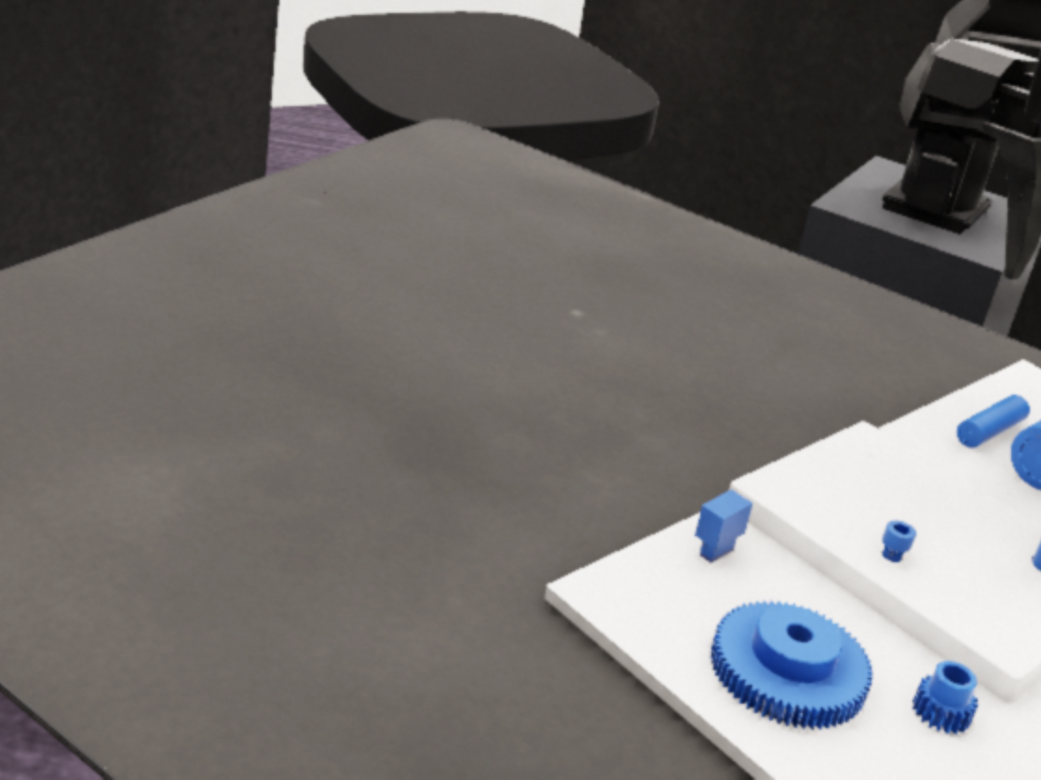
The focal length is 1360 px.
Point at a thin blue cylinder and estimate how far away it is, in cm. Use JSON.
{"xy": [980, 425], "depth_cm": 70.0}
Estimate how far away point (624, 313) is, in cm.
81.2
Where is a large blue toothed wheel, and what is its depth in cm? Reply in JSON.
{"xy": [758, 656], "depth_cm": 53.5}
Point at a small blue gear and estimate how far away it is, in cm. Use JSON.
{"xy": [954, 695], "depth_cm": 52.1}
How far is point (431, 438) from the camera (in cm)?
67.7
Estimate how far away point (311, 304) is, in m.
0.781
